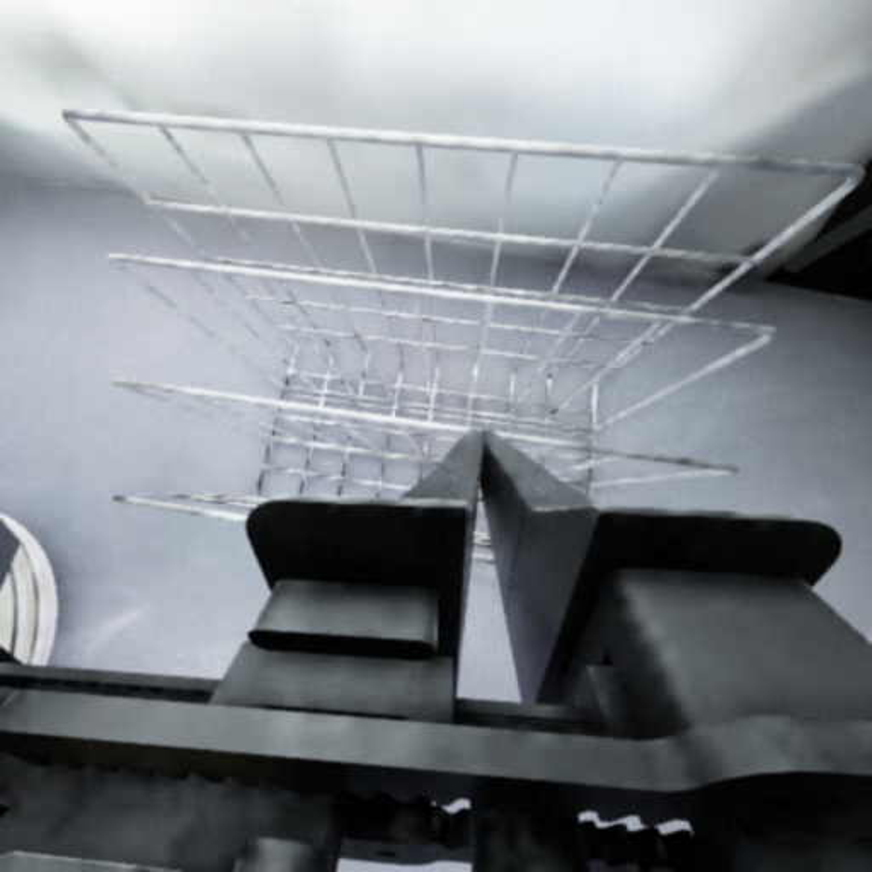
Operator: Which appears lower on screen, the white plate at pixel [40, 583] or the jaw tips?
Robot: The white plate at pixel [40, 583] is lower in the shot.
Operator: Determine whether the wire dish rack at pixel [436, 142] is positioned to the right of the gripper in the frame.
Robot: no
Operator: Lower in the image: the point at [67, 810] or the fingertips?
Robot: The point at [67, 810] is lower in the image.
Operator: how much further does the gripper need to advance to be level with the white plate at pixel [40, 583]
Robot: Moving straight along its axis, the tool tip reaches the level of the white plate at pixel [40, 583] after 7 mm.
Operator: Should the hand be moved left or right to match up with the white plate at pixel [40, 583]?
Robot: Horizontally, the white plate at pixel [40, 583] is offset from the gripper to the left.
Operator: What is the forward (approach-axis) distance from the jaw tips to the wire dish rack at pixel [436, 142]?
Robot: In the gripper's forward direction, the gap from the tips to the wire dish rack at pixel [436, 142] measures 21 mm.
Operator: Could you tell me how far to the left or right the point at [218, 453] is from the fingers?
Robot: The left/right gap between the gripper fingers and the point at [218, 453] measures 186 mm to the left.
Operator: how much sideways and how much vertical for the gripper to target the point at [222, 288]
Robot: Depth aside, aligning with the point at [222, 288] needs a move of 211 mm to the left and 42 mm up.
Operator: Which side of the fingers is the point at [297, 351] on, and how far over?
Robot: The horizontal offset in the image from the tool tip to the point at [297, 351] is 137 mm to the left.
